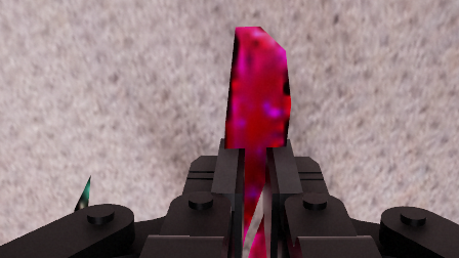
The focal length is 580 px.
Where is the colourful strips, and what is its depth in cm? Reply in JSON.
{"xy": [252, 84], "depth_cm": 14.1}
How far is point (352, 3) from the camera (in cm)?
19.8
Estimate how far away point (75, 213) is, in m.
0.108
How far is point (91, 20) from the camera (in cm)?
19.7
